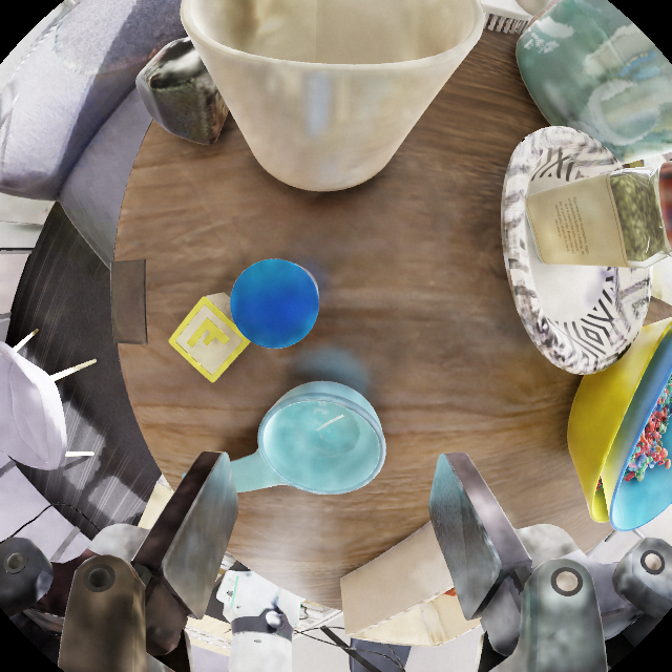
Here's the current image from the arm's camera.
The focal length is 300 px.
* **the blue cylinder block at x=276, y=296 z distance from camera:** 92 mm.
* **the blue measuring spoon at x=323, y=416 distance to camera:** 164 mm.
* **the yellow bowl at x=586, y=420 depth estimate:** 148 mm.
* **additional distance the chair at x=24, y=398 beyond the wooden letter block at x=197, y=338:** 714 mm.
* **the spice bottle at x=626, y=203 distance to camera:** 71 mm.
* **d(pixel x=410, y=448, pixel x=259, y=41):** 232 mm.
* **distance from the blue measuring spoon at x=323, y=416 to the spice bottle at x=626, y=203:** 186 mm.
